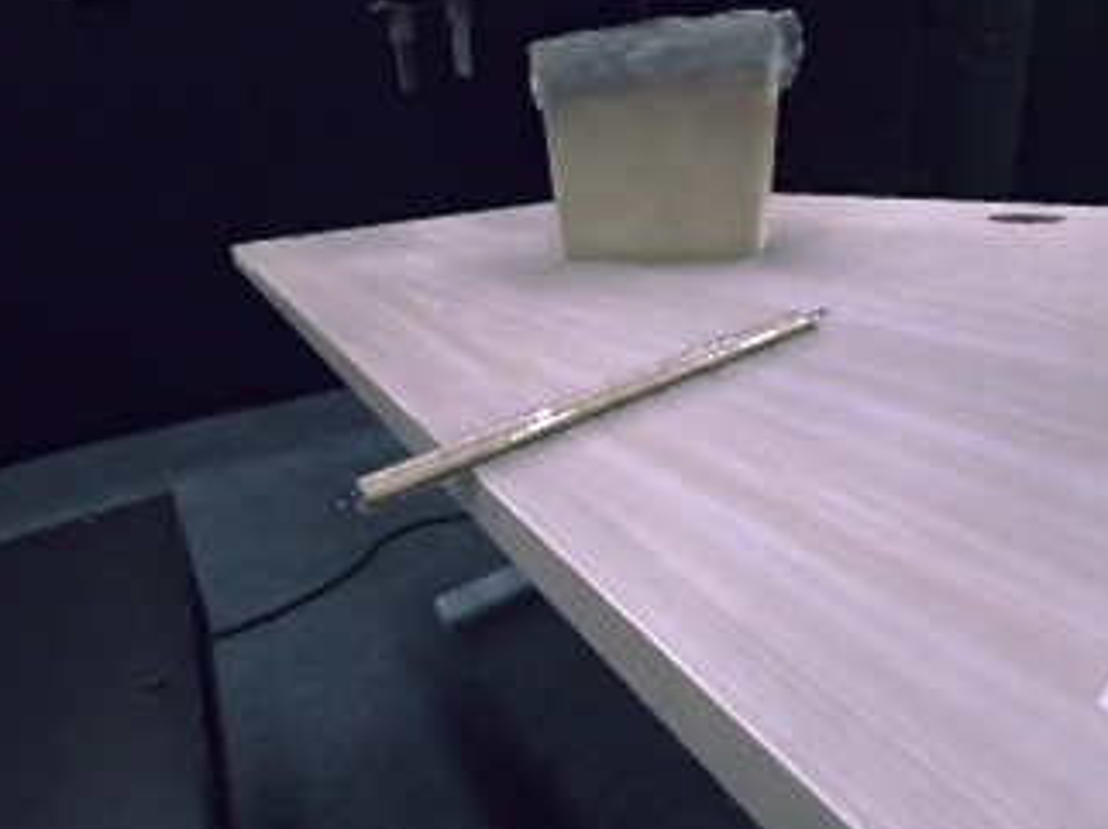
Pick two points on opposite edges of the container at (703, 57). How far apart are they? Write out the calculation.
Real size ≈ 16.8 cm
Edges: (529, 70), (801, 50)
Size in pixels = sqrt((801 - 529)^2 + (70 - 50)^2) = 273 px
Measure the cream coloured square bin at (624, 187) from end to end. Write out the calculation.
Real size ≈ 14.7 cm
Edges: (550, 173), (769, 173)
Size in pixels = 769 - 550 = 219 px
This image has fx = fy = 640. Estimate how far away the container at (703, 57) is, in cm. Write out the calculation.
Distance from the camera = focal length * real size / size in pixels = 640 * 16.8 / 273 = 39.4 cm
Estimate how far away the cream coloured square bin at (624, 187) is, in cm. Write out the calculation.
Distance from the camera = focal length * real size / size in pixels = 640 * 14.7 / 219 = 43.0 cm
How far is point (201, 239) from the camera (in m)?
1.26
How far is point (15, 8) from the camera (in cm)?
105.2
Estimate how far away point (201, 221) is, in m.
1.25
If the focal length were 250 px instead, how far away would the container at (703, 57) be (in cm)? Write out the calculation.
Distance from the camera = focal length * real size / size in pixels = 250 * 16.8 / 273 = 15.4 cm
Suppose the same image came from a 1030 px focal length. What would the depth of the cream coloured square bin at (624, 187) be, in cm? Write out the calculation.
Distance from the camera = focal length * real size / size in pixels = 1030 * 14.7 / 219 = 69.1 cm
